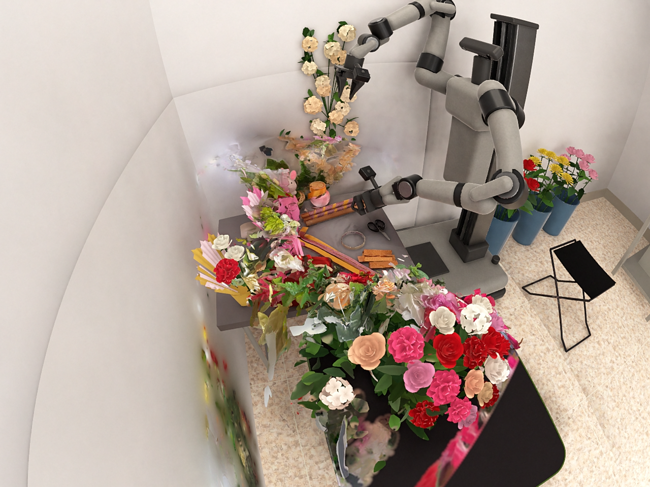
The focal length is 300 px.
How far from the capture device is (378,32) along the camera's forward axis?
0.737 meters

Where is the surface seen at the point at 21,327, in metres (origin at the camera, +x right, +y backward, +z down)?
(-0.314, -0.193, 0.088)

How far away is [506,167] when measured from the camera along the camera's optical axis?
1.940 feet

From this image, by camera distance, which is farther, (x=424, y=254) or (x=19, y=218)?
(x=424, y=254)

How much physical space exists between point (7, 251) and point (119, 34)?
56.8 centimetres

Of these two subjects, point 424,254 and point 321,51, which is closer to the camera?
point 321,51

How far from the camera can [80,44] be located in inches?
12.66

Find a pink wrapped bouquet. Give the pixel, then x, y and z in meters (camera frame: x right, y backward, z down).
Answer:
(271,214), at (-0.149, -0.834, -0.080)

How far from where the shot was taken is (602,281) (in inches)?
38.13

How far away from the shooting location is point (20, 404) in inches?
6.13

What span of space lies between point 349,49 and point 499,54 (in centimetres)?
50.3

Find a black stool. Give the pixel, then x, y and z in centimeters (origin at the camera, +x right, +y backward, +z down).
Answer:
(581, 259), at (121.0, -107.6, 7.8)

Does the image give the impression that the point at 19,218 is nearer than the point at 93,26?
Yes

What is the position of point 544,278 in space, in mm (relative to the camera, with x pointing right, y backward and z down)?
(1229, -1391, 195)

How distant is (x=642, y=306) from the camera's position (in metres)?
1.127

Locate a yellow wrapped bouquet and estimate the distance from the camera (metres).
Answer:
(226, 259), 0.694 metres

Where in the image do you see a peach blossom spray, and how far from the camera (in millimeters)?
[322, 140], 1022 millimeters

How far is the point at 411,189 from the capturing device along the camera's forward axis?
31.10 inches

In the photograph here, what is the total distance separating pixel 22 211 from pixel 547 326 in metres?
1.807

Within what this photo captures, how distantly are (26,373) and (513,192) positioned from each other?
85.6cm

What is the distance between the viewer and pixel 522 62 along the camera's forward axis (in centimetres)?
69.3
